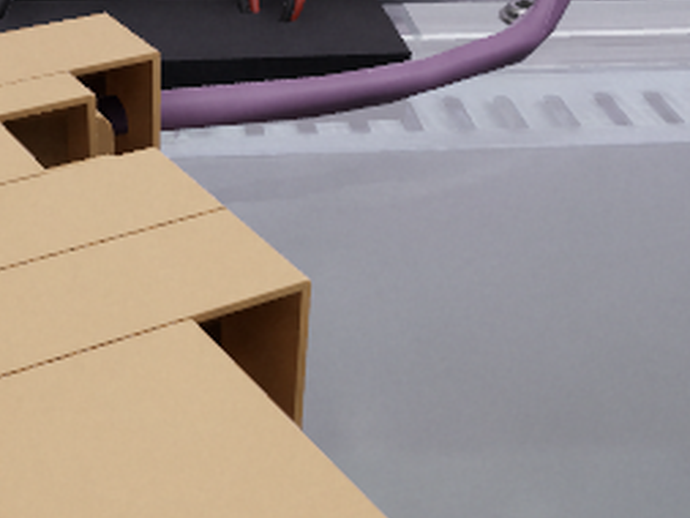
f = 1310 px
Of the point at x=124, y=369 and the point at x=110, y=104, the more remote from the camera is the point at x=110, y=104.
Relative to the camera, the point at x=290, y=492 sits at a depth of 121 millimetres.
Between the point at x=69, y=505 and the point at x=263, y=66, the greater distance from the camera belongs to the point at x=263, y=66.
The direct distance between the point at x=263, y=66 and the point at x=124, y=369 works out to 140 millimetres.
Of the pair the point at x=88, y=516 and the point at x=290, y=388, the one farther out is the point at x=290, y=388.
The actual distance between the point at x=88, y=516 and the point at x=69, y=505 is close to 2 millimetres.
